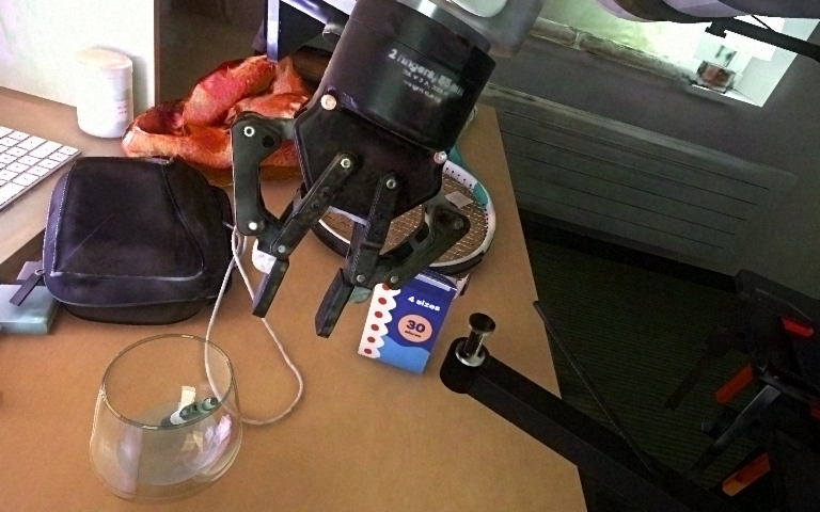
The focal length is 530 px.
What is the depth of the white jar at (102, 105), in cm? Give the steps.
Actual size ≈ 11.1 cm
Opposite edges: (101, 49), (103, 137)
Apparent size = √((103 - 101)² + (137 - 49)²) = 88 px
Distance = focal length · actual size / apparent size = 530 · 11.1 / 88 = 66.9 cm
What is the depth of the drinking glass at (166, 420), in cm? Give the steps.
Actual size ≈ 11.1 cm
Opposite edges: (166, 334), (166, 505)
Apparent size = 505 - 334 = 171 px
Distance = focal length · actual size / apparent size = 530 · 11.1 / 171 = 34.4 cm
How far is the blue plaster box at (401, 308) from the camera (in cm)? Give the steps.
Actual size ≈ 6.8 cm
Opposite edges: (372, 299), (443, 323)
Apparent size = √((443 - 372)² + (323 - 299)²) = 75 px
Distance = focal length · actual size / apparent size = 530 · 6.8 / 75 = 48.1 cm
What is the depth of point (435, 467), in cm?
44.6
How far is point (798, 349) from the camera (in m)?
0.75
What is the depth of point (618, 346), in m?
1.95
